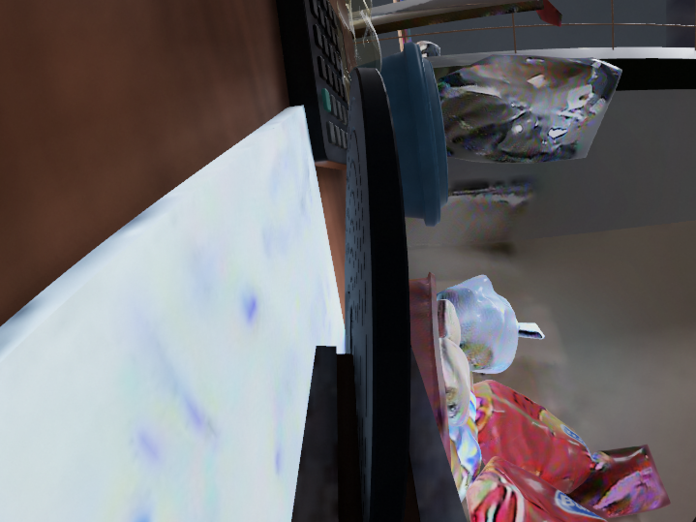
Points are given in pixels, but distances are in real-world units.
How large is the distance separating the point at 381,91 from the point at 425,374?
0.385 m

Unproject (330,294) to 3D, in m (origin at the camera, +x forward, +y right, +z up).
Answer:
(0.229, -0.008, -0.016)

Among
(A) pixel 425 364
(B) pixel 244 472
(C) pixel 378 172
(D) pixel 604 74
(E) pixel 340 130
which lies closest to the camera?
(C) pixel 378 172

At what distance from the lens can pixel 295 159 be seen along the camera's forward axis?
0.183 metres

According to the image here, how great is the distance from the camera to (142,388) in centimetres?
7.1

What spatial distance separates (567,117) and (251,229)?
0.737 metres

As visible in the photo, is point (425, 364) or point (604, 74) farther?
point (604, 74)

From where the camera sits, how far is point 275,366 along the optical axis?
0.138 meters

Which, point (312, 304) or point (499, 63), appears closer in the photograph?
point (312, 304)

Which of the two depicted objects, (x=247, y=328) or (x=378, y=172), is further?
(x=247, y=328)

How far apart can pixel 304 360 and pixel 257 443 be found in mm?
56

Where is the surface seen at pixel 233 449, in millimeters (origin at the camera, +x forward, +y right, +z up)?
(102, -26, -44)

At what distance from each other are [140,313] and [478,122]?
0.696 metres

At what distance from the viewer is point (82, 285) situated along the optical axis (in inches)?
2.32

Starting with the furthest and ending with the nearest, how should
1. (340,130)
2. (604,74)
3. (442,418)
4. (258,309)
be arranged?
(604,74) > (442,418) > (340,130) > (258,309)

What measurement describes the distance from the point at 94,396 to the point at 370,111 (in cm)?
5.6

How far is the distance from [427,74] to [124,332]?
0.399 m

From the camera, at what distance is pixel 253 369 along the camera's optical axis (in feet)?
0.395

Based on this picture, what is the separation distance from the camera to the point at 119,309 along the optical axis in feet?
0.220

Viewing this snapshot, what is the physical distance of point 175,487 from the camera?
0.248 ft

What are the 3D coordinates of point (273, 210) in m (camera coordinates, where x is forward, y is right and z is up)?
(0.150, -0.024, 0.016)

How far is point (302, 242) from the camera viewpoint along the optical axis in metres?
0.183

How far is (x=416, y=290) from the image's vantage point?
0.537 meters
